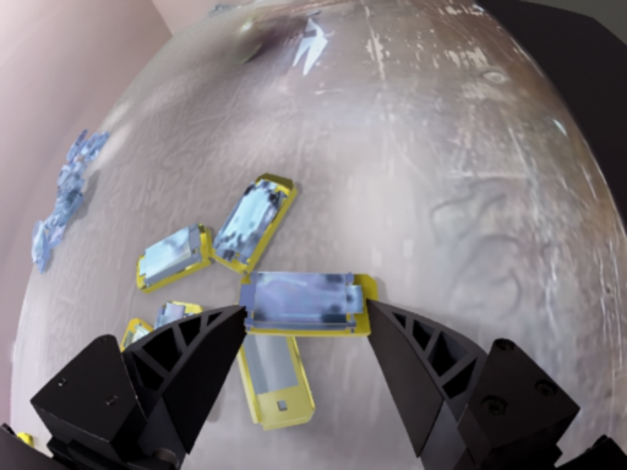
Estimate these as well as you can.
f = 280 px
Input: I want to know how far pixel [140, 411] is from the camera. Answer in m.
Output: 0.040 m
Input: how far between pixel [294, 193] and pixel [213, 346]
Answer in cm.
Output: 10.3 cm
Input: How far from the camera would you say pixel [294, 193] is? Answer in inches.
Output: 6.4 in
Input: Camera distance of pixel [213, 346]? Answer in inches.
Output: 3.2 in
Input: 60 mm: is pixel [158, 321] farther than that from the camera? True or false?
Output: true
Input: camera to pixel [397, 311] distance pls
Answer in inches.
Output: 4.0 in
